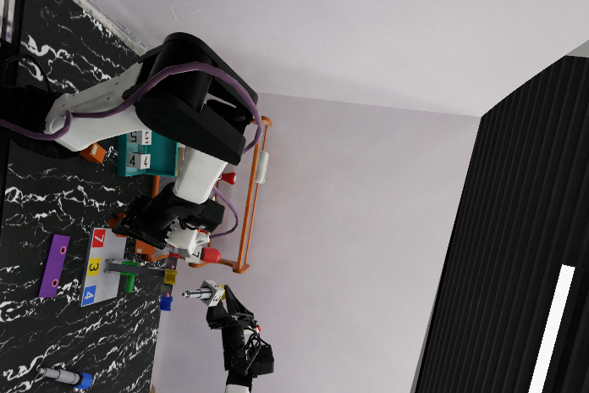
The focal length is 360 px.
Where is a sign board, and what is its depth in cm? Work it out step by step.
Position in the image: (60, 242)
Edges: (45, 297), (60, 235)
Size in the image = sqrt((60 - 45)^2 + (297 - 235)^2) = 64 px
Physical size ≈ 12.8 cm
Distance from the camera = focal length * physical size / size in the image = 360 * 12.8 / 64 = 72.0 cm
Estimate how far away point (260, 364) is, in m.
0.88
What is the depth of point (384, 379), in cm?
125.1
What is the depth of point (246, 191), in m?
1.27
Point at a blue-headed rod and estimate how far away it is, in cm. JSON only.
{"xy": [65, 376], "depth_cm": 81.4}
